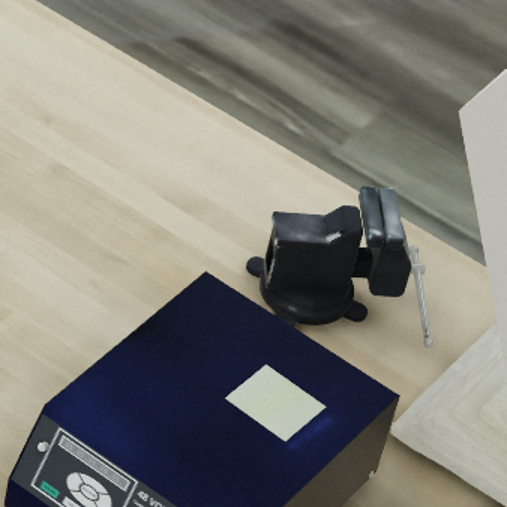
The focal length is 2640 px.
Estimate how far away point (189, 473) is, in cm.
285.9
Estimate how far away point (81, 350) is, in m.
3.182
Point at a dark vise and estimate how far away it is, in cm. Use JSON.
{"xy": [306, 260], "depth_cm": 323.1}
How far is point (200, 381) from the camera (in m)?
2.963
